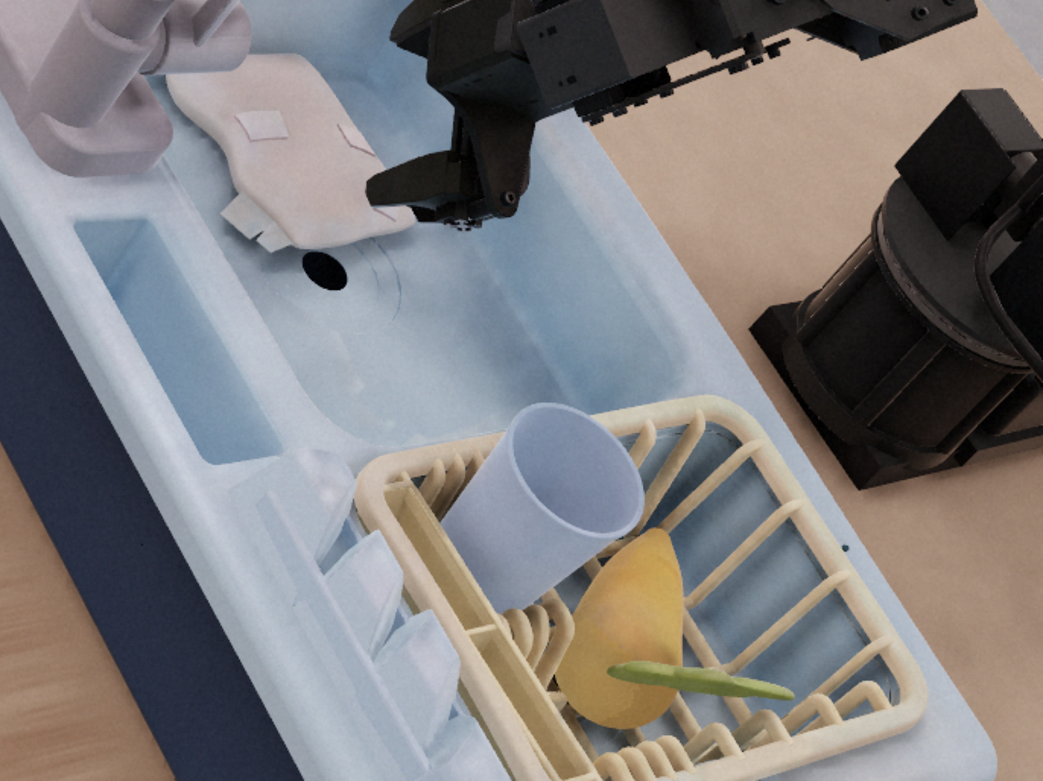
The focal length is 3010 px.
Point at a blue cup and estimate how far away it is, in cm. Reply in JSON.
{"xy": [511, 544], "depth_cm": 91.3}
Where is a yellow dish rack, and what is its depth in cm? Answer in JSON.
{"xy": [493, 670], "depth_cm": 91.3}
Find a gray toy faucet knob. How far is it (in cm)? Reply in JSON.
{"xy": [219, 18], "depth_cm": 93.7}
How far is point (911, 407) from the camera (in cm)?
124.0
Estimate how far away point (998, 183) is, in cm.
121.6
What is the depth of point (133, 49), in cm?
92.3
